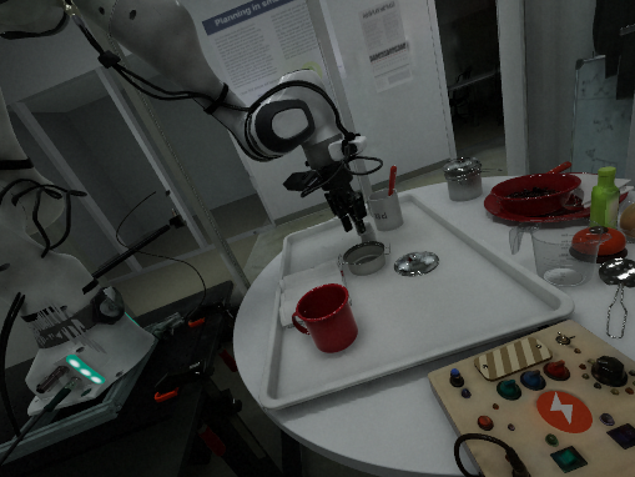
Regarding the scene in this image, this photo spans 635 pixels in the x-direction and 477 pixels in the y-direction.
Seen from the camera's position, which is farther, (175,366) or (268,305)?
(268,305)

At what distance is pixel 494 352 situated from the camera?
0.330 meters

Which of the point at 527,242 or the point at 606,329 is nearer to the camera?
the point at 606,329

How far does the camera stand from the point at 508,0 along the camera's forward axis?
1412mm

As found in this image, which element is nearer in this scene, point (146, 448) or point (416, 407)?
point (416, 407)

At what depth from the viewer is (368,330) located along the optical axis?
0.478 m

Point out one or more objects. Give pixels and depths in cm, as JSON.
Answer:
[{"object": "red mug", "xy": [317, 315], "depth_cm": 51.4}, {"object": "red bowl", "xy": [525, 209], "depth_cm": 58.7}, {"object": "clear measuring cup", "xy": [564, 246], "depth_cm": 37.7}, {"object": "silver pot", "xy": [364, 259], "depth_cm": 69.7}]

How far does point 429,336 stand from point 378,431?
0.156 meters

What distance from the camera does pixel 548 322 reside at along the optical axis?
345 millimetres

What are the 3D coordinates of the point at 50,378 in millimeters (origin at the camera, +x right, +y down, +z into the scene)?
(-433, 231, 484)

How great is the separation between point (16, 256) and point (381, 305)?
57.9 centimetres

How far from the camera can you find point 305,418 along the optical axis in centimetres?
38.2

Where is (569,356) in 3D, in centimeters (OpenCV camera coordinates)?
(28.2, 13.2, 29.8)

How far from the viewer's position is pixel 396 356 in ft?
1.346

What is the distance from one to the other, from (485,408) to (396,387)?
11.6cm

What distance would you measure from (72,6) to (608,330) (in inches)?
30.06

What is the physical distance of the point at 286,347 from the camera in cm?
51.8

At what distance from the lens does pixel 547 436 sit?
0.788 ft
